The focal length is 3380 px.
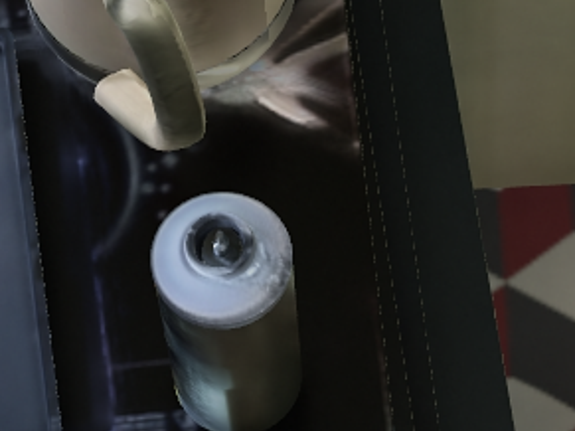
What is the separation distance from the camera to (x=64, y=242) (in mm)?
1882

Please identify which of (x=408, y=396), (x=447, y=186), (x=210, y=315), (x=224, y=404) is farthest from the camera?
(x=447, y=186)

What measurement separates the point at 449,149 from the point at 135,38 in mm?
394

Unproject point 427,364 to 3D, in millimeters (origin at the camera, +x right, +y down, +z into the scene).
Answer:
(80, 86, 1938)

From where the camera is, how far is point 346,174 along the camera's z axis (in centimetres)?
189.2

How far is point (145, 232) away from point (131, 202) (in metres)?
0.02

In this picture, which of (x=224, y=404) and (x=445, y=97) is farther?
(x=445, y=97)

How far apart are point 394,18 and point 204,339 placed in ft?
1.46

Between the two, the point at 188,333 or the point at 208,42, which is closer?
the point at 188,333

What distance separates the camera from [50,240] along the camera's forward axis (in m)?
1.88

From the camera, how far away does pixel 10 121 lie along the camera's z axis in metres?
1.89

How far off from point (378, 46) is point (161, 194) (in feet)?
0.65

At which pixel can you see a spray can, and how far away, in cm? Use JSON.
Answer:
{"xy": [216, 297], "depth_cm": 166.5}

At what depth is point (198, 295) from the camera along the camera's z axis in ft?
5.47

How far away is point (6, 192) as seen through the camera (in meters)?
1.87

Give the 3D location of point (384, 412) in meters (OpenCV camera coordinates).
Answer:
(0.053, 0.107, 1.839)

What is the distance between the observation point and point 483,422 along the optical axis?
1.99 metres

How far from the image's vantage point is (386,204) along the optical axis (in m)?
1.98
